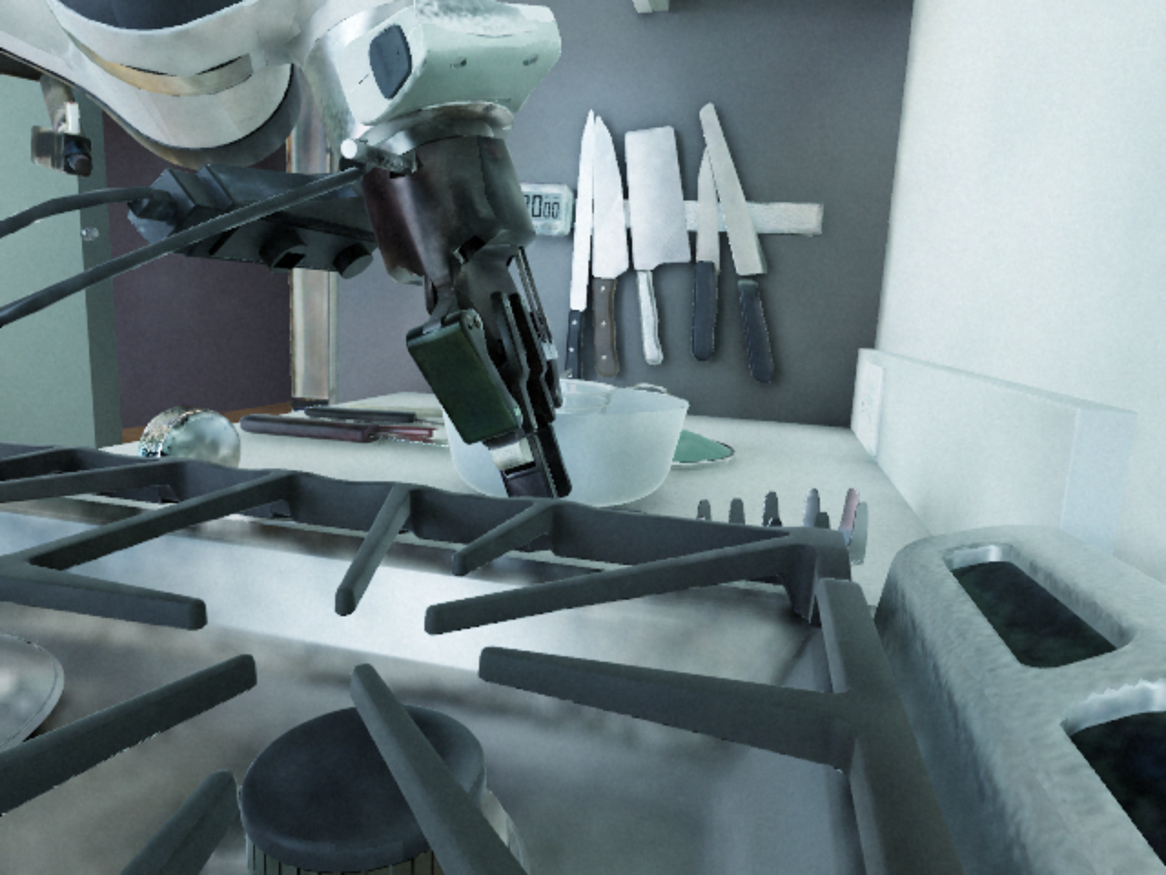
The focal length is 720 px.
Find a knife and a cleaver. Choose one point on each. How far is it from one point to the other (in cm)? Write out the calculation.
Knife: at (733, 192), depth: about 89.8 cm
Cleaver: at (656, 185), depth: about 92.0 cm
Gap in the image plane: about 9.4 cm
Depth gap = 92.0 - 89.8 = 2.2 cm
Distance = sqrt(gap in the image plane^2 + depth gap^2) = sqrt(9.4^2 + 2.2^2) = 9.7 cm
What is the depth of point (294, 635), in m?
0.325
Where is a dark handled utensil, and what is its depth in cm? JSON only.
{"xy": [283, 427], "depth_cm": 66.4}
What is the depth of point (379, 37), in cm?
28.3
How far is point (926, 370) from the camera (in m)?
0.509
